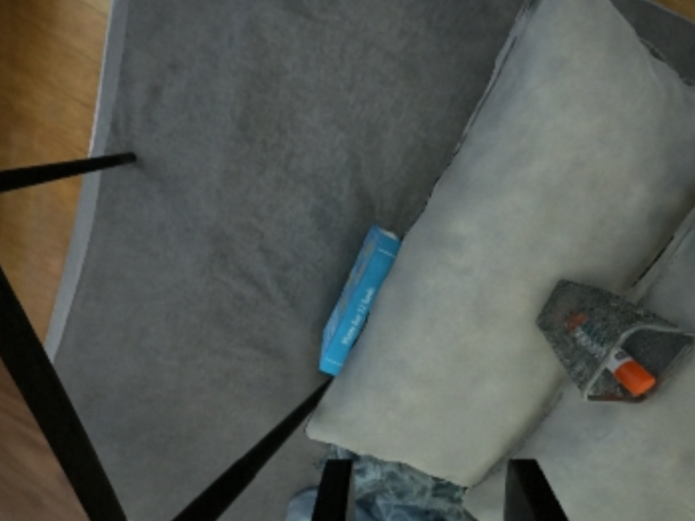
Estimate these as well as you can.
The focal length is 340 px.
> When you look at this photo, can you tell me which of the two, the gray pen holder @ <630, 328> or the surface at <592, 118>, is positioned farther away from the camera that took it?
the surface at <592, 118>
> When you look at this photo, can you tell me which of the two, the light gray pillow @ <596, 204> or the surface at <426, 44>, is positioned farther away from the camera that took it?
the surface at <426, 44>
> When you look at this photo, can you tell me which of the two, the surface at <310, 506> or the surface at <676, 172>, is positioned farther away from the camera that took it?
the surface at <310, 506>
